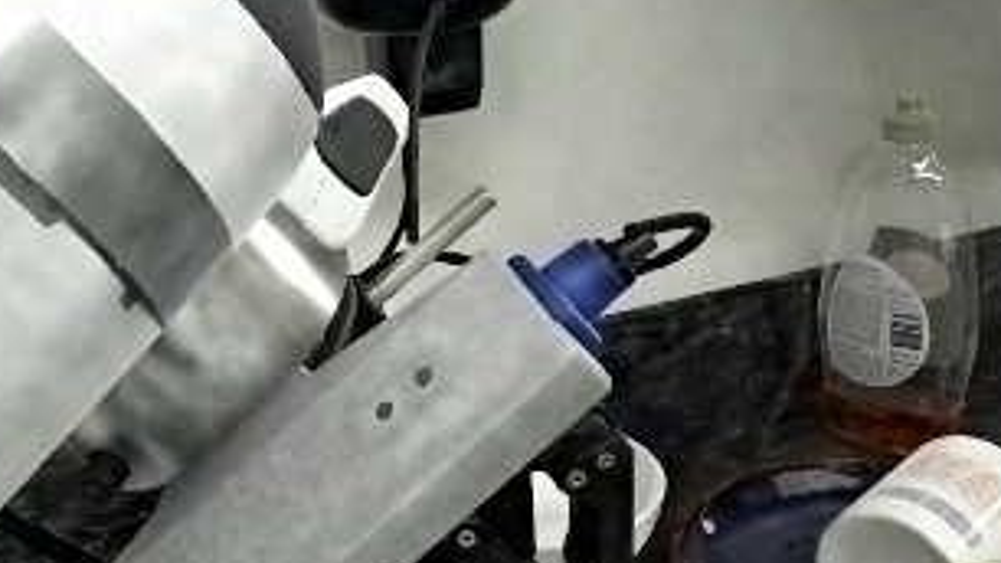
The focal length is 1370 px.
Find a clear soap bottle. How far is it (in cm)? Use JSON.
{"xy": [878, 364], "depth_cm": 85.2}
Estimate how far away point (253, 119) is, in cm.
23.0
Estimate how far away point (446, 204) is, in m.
0.798
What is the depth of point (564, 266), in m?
0.287
